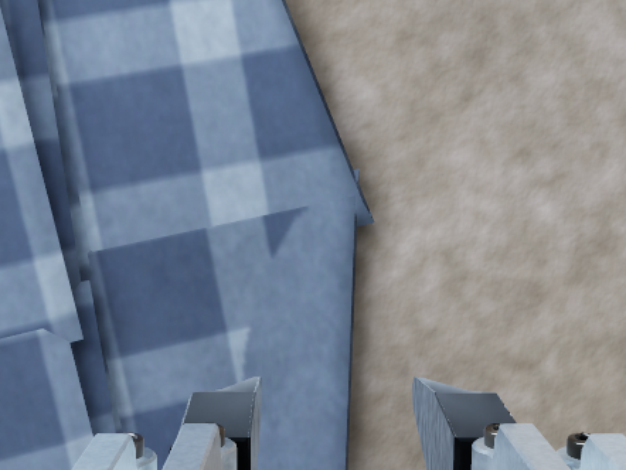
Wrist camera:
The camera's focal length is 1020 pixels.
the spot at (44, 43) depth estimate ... 22.7 centimetres
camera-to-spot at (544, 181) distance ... 26.1 centimetres
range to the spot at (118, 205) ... 23.6 centimetres
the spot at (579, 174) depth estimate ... 26.2 centimetres
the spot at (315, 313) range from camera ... 24.9 centimetres
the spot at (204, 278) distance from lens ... 24.2 centimetres
